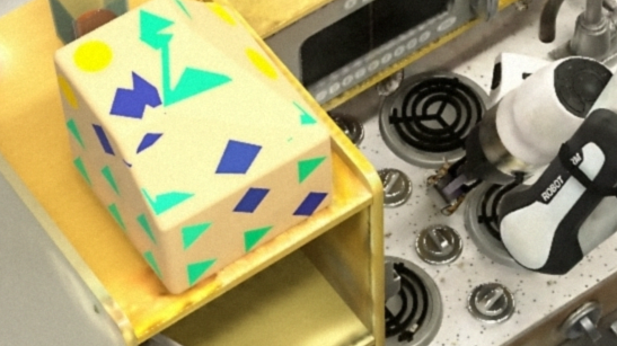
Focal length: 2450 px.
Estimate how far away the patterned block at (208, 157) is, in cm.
222.4
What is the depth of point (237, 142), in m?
2.120
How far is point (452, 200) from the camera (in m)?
2.616
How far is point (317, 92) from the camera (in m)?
2.529
